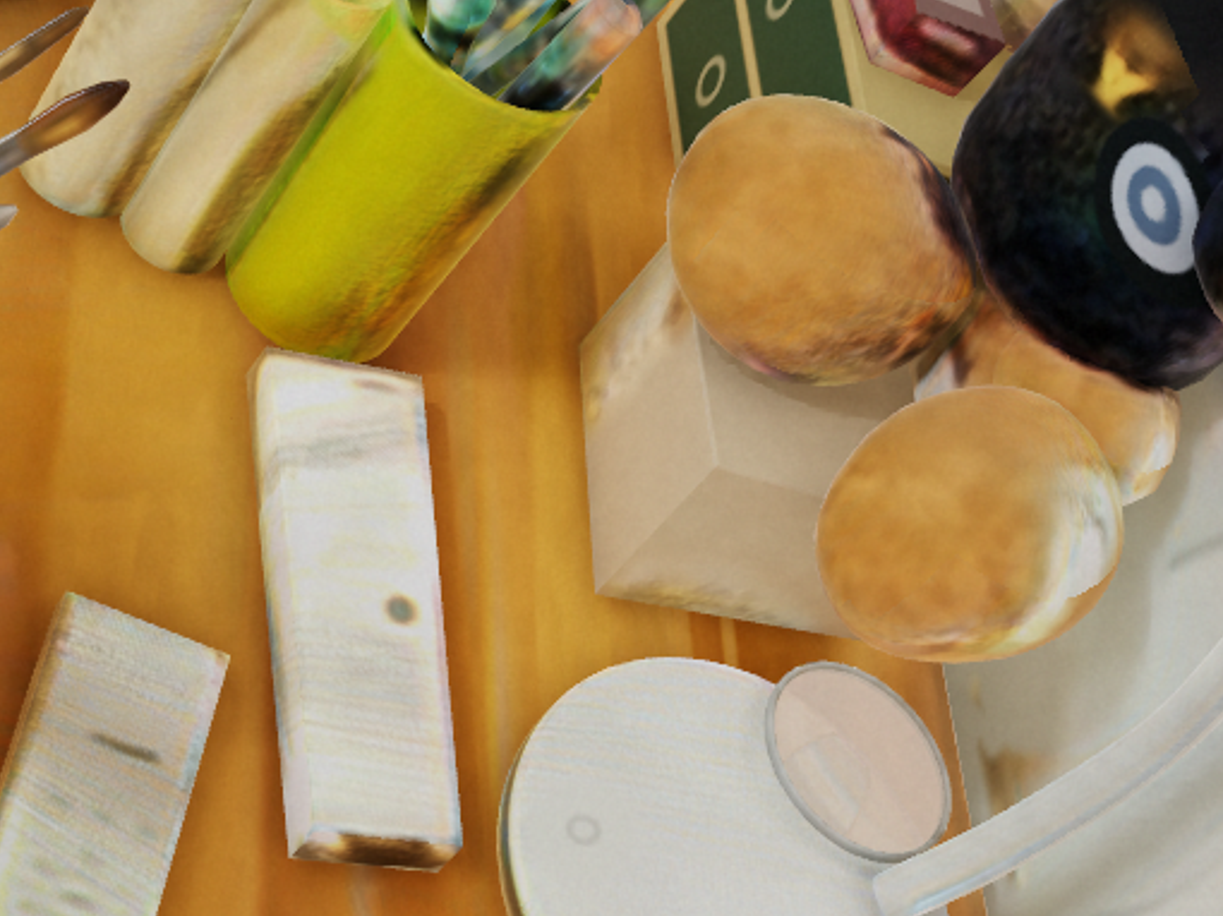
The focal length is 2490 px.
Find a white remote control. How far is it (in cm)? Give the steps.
Pixel: (365, 703)
Opposite edges: (268, 617), (440, 602)
Size in pixels = sqrt((440 - 268)**2 + (617 - 602)**2) = 173 px
Actual size ~ 4.9 cm
Distance = focal length * actual size / size in pixels = 2490 * 4.9 / 173 = 70.5 cm
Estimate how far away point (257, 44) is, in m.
0.694
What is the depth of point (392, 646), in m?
0.689
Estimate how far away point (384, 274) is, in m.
0.734
